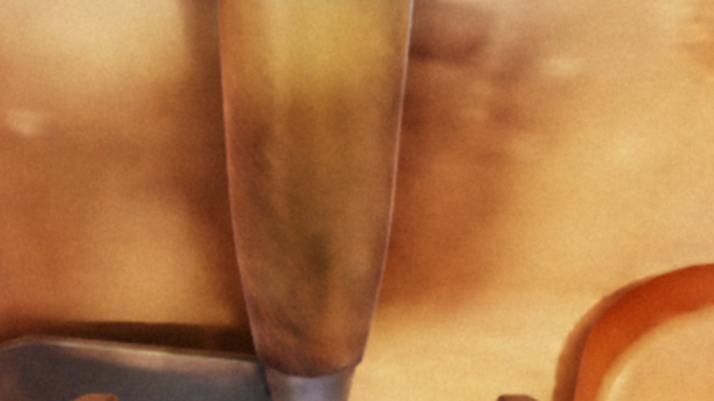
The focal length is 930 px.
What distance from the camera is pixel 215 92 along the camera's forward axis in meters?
0.163

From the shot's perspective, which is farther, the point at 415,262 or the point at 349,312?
the point at 415,262

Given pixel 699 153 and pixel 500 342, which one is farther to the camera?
pixel 500 342

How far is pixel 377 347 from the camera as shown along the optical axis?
19.8 cm

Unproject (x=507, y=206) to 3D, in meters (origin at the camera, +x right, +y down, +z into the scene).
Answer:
(0.029, 0.001, 0.177)

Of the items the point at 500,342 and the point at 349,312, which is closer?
the point at 349,312

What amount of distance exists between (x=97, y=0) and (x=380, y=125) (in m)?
0.053

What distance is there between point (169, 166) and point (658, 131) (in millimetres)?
89

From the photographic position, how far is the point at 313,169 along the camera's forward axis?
0.453ft

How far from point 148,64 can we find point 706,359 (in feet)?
0.390

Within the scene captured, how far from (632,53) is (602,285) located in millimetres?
51

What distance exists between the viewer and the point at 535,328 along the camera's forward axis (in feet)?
0.640

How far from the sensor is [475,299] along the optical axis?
0.625ft

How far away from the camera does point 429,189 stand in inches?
6.88

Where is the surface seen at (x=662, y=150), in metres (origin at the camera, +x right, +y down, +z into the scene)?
(0.055, -0.009, 0.171)

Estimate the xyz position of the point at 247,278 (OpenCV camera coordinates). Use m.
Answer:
(-0.019, 0.013, 0.156)

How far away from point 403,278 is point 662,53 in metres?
0.064

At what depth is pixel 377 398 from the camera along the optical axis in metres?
0.206

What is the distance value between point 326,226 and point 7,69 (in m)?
0.063

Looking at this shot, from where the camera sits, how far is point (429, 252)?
7.22 inches

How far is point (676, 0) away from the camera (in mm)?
155
